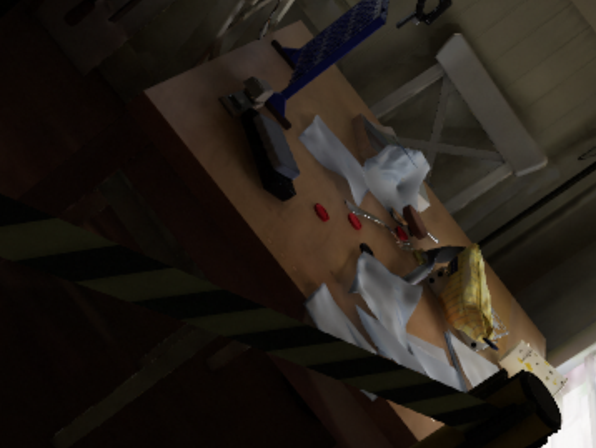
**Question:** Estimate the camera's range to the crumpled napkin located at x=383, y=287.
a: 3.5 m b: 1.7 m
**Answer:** b

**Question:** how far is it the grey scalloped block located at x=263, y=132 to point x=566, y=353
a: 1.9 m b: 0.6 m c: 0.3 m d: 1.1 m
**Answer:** d

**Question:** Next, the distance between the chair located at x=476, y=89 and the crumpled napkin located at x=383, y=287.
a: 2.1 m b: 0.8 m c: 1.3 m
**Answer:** c

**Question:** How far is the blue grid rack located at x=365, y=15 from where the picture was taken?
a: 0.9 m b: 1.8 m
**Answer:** b

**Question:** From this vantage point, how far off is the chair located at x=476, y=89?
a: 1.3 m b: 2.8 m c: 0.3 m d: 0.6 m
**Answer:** b

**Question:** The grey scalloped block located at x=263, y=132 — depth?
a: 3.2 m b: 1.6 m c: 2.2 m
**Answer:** b

